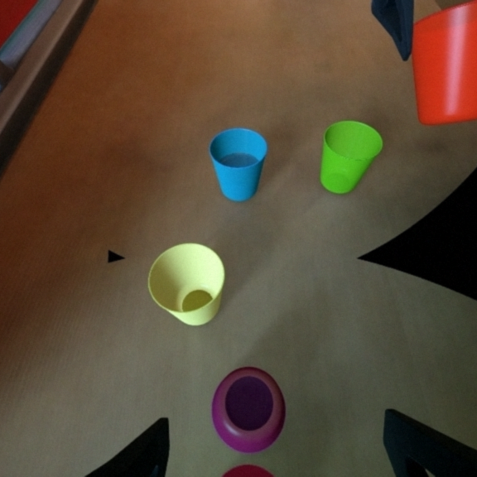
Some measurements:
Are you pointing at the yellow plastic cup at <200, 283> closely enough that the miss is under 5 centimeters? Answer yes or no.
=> No
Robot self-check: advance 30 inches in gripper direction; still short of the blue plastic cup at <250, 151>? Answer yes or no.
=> No
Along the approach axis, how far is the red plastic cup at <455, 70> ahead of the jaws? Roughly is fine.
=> 6 inches
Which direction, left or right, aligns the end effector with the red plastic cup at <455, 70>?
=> Right
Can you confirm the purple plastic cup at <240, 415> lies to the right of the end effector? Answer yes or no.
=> No
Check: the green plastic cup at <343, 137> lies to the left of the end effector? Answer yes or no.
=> No
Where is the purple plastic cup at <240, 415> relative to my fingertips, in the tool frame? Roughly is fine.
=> 1 inch to the left / 4 inches down / 5 inches forward
